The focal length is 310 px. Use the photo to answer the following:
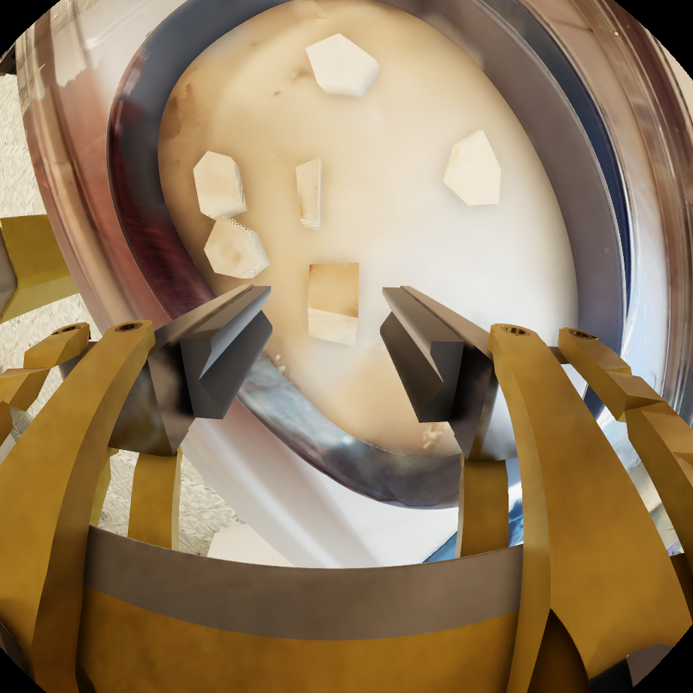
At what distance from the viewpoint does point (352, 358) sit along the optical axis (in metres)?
0.198

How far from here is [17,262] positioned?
29.9 cm

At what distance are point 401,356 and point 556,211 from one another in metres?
0.181

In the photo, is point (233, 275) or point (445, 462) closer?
point (233, 275)

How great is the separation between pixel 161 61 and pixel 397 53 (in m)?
0.143

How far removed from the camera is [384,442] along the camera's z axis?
22.2 cm

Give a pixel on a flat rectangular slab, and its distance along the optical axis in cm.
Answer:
(330, 300), 16.9 cm

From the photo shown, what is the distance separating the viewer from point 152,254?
13.7 cm

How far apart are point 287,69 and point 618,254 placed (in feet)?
0.782

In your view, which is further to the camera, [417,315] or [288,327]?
[288,327]

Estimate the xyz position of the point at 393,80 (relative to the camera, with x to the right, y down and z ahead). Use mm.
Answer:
(30, -161, 136)

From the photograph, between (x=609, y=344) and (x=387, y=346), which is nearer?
(x=387, y=346)

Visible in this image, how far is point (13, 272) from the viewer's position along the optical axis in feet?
0.966

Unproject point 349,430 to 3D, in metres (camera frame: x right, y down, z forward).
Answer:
(0.002, 0.060, 0.216)

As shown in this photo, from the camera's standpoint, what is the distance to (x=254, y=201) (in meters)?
0.160

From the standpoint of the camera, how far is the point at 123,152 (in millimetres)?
114

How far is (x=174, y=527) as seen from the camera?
0.131 feet

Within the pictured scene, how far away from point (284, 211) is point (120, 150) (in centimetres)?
10.5
